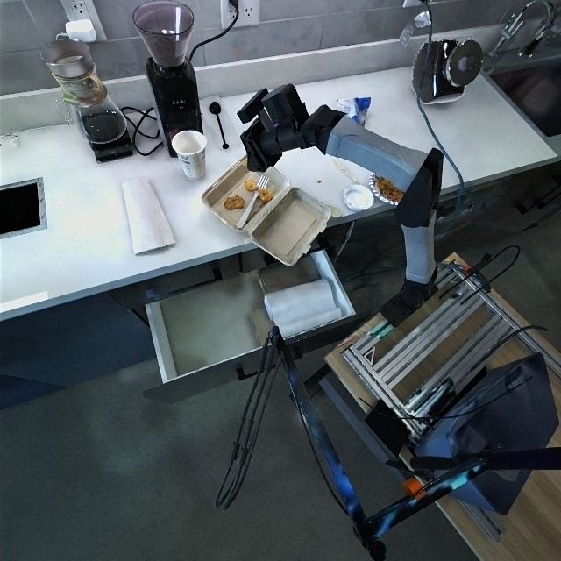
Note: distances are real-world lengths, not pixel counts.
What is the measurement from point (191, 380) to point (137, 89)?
0.907 meters

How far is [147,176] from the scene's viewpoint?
927 mm

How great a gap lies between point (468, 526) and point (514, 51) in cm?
182.4

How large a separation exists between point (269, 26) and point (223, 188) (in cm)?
54.6

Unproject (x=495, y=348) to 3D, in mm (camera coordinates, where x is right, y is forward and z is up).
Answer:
(543, 788, -171)

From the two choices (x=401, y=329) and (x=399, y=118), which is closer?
(x=401, y=329)

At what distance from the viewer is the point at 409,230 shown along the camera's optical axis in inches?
26.54

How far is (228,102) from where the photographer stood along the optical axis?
108.9cm

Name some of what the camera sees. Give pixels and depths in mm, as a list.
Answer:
- glass coffee carafe (107, 117): 877 mm
- folded paper towels (142, 204): 859 mm
- black coffee grinder (168, 91): 793 mm
- beige takeout clamshell container (292, 234): 878 mm

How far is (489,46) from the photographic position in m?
1.338

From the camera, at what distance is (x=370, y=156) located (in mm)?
597

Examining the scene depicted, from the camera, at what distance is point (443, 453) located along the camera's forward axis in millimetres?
670

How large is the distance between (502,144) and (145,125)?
4.075 ft

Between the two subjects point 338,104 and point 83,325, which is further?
point 338,104

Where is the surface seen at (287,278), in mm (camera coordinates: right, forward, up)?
(29, 1198, 8)

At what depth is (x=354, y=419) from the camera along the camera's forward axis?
1301 millimetres

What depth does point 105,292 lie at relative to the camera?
84.0 cm

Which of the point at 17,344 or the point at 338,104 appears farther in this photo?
the point at 338,104
